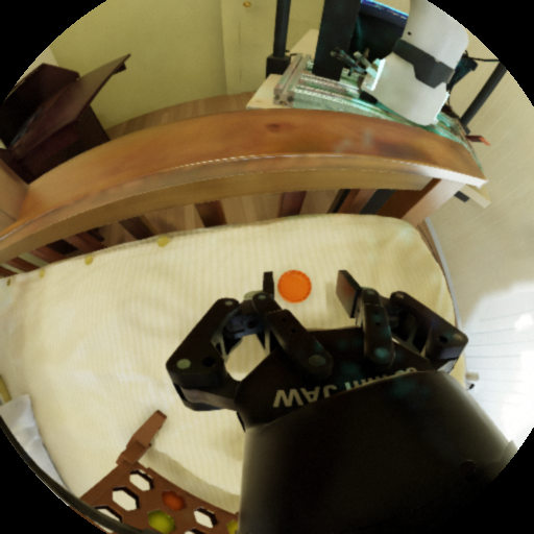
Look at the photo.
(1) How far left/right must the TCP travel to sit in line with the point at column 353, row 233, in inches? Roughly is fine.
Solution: Right: 3 in.
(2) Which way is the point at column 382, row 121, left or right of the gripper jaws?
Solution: Right.
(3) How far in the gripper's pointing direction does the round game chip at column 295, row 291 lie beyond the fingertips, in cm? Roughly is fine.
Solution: 2 cm.
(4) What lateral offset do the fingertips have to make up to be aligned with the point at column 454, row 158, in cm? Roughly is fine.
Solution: Right: 19 cm.
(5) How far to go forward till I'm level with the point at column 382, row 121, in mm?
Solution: 52 mm.
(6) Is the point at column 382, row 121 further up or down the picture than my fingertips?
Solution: Up.
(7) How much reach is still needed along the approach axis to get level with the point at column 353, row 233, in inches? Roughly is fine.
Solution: 3 in.
